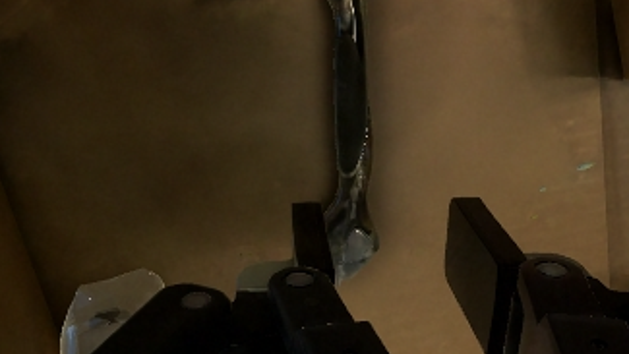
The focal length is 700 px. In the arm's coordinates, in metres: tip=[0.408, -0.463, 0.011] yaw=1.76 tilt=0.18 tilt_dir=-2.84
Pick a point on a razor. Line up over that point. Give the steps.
Razor: at (351, 33)
Spot straight below the gripper: (342, 169)
Offset right in the image ≈ 0.003 m
Offset up in the image ≈ 0.050 m
Image right, in the arm's axes = (cos(yaw), sin(yaw)) = (cos(1.76), sin(1.76)) = (-0.188, 0.982)
Image up, in the arm's axes = (-sin(yaw), cos(yaw)) = (-0.982, -0.188)
Move = offset right × image right + offset up × image up = 0.003 × (-0.188, 0.982) + 0.050 × (-0.982, -0.188) = (-0.050, -0.006) m
New position = tip + move = (0.408, -0.463) + (-0.050, -0.006) = (0.358, -0.469) m
Distance to move = √((-0.050)² + (-0.006)²) = 0.050 m
Lined up to begin with (within 0.02 m)? 0.050 ≥ 0.02, so no
